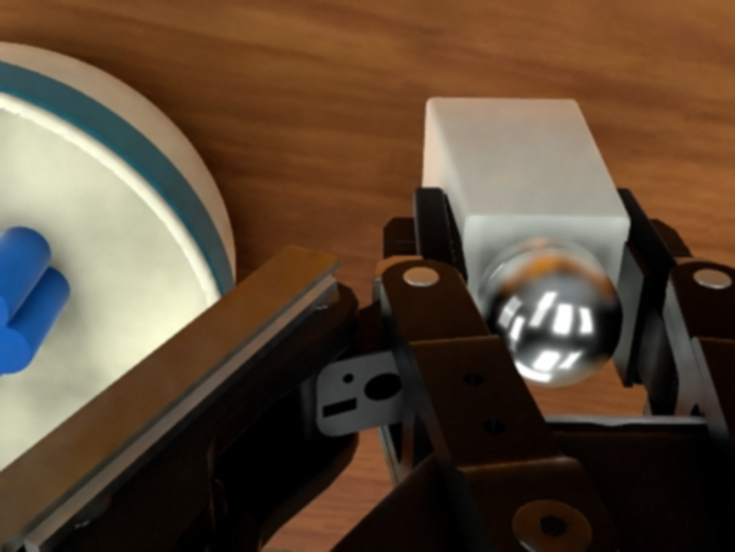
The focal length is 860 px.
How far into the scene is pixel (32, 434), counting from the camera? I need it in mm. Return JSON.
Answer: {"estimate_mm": 269}
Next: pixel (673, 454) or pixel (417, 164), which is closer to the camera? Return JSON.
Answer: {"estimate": "pixel (673, 454)"}
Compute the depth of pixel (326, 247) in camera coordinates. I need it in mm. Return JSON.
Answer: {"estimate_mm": 264}
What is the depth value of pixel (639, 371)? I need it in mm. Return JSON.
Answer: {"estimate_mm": 146}
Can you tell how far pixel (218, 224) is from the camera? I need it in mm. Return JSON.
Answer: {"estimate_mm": 227}
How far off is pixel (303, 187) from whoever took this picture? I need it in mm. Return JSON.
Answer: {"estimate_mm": 254}
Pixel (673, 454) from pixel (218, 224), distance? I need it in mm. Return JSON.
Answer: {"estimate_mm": 151}
